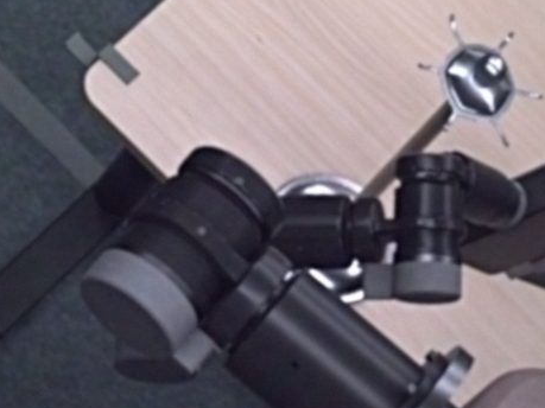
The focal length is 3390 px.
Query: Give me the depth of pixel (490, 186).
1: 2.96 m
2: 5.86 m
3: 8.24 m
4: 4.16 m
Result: 1
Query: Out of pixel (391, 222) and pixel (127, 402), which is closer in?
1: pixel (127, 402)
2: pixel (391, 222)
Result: 2
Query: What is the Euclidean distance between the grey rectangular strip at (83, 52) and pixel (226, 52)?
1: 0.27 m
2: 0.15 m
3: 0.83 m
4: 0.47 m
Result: 2
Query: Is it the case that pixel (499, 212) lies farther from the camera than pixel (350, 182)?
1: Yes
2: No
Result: 2
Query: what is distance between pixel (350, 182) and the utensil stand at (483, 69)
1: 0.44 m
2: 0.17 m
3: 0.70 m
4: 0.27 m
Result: 1
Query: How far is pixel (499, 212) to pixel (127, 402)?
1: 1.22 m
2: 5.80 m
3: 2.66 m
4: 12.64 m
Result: 1
